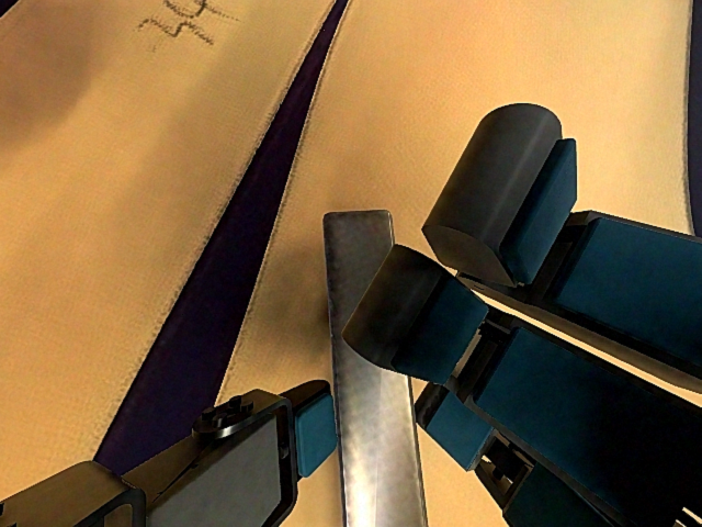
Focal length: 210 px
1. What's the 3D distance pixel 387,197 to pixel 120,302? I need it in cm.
I get 18.7 cm.
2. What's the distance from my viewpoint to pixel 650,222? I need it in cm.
About 16.2 cm.
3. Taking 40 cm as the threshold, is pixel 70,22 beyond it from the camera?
No
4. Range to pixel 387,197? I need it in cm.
About 15.2 cm from the camera.
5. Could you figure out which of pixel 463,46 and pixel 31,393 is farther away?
That would be pixel 463,46.
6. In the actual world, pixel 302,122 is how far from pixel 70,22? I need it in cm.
About 18.9 cm, straight-line.
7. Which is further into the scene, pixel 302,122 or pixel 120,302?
Pixel 302,122 is deeper.
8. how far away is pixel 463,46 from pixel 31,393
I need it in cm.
Around 38.1 cm.
